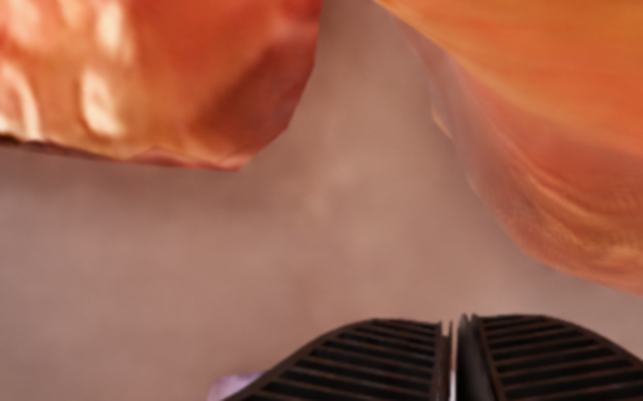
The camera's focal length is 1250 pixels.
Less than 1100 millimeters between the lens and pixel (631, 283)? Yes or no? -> Yes
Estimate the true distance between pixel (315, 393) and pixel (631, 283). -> About 345 millimeters
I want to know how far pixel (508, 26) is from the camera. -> About 144 millimeters
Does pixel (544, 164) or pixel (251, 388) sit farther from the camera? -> Pixel (544, 164)
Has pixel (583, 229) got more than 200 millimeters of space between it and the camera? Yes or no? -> Yes
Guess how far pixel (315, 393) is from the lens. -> About 125 millimeters
